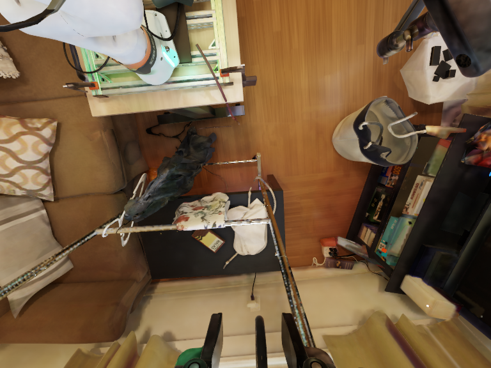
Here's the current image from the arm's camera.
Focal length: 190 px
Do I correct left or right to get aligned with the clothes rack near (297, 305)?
right
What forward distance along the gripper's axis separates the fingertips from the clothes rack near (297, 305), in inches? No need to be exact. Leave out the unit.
9
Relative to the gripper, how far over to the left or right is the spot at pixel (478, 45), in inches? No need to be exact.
10 to the right
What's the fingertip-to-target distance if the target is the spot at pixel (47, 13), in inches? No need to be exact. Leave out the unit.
13
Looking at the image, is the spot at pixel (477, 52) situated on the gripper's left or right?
right
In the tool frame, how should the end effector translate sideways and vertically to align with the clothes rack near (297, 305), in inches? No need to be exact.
4 to the right and 5 down
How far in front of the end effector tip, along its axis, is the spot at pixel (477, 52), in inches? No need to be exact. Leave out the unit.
3
